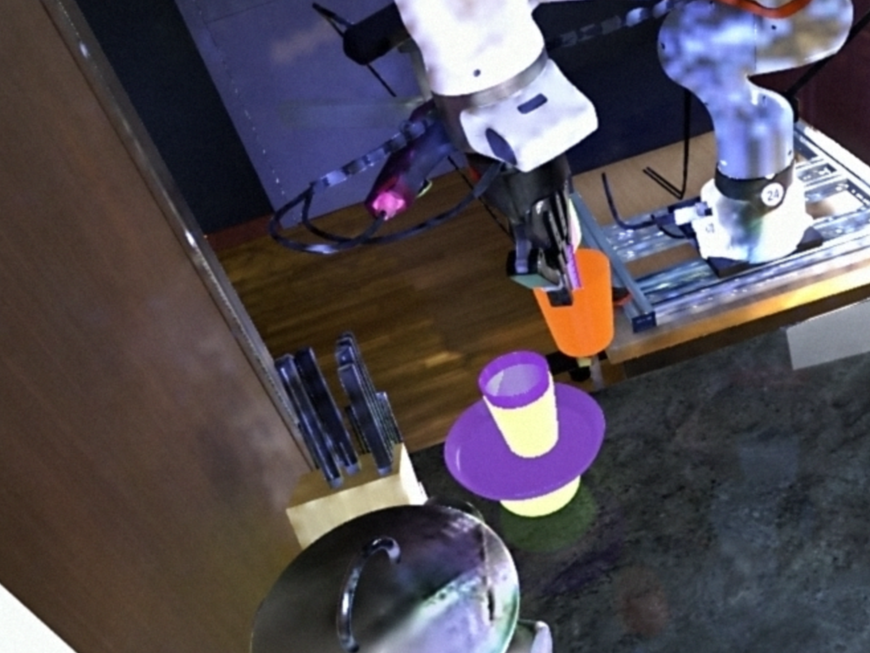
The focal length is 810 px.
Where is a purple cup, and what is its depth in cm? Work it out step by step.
Position in the image: (518, 376)
Endpoints: (484, 396), (546, 364)
Apparent size = sqrt((546 - 484)^2 + (396 - 364)^2) = 70 px
Actual size: about 7.7 cm
Distance from the camera = focal length * actual size / apparent size = 810 * 7.7 / 70 = 89.1 cm
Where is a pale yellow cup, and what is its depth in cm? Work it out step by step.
Position in the image: (522, 427)
Endpoints: (500, 429), (556, 409)
Apparent size = sqrt((556 - 500)^2 + (429 - 409)^2) = 59 px
Actual size: about 6.5 cm
Distance from the camera = focal length * actual size / apparent size = 810 * 6.5 / 59 = 89.2 cm
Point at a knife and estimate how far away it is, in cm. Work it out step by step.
Position in the image: (325, 462)
Endpoints: (280, 357), (336, 487)
Apparent size = sqrt((336 - 280)^2 + (487 - 357)^2) = 142 px
Actual size: about 12.8 cm
Distance from the camera = focal length * actual size / apparent size = 810 * 12.8 / 142 = 73.0 cm
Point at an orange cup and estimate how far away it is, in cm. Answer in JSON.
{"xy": [585, 325], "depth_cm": 76.6}
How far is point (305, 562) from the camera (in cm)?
51.5
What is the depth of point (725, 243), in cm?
131.2
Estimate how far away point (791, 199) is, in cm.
126.5
